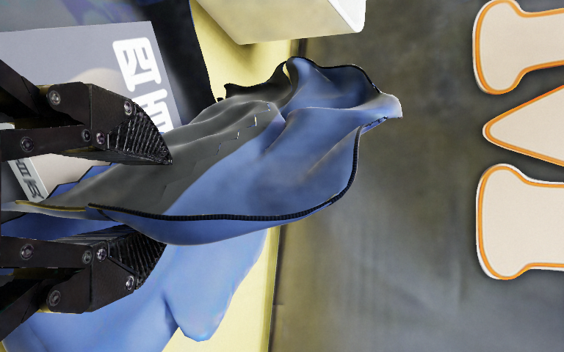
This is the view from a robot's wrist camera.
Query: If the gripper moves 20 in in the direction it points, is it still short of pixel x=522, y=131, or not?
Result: Nope.
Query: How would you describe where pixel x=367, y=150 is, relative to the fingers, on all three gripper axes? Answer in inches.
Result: Right: 7.3 in; up: 2.6 in; forward: 14.6 in.
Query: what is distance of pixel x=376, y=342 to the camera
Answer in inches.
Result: Approximately 19.6 in.
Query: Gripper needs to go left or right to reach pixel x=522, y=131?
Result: Right.
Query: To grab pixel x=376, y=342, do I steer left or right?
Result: Right.
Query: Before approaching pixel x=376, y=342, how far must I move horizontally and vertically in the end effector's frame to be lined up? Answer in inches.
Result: Right: 7.4 in; down: 9.1 in.
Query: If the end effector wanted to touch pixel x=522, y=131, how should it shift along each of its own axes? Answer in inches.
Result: Right: 14.0 in; up: 2.9 in; forward: 9.9 in.
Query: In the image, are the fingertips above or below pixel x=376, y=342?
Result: Above.
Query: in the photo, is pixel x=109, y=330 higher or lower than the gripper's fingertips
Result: Lower.
